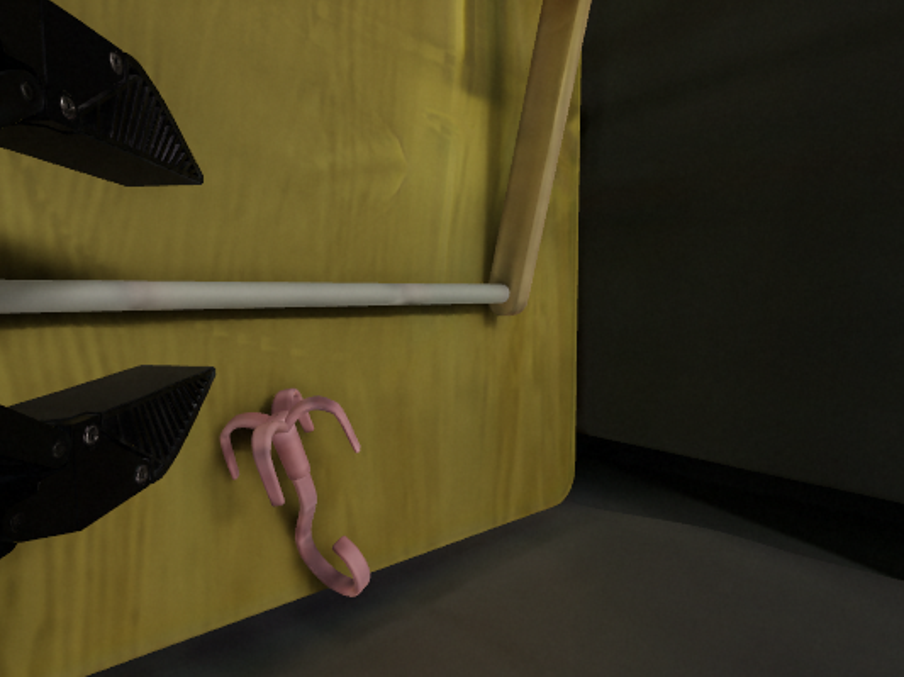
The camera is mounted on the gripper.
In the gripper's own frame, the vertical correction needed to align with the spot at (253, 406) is 67 millimetres down.
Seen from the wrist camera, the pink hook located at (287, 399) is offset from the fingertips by 13 millimetres to the right.
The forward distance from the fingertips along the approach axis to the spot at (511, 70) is 239 millimetres.
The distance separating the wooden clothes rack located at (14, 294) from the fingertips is 70 millimetres.
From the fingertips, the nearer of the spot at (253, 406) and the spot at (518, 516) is the spot at (253, 406).
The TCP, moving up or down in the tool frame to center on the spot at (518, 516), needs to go 184 millimetres down.
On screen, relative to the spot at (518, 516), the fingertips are higher.
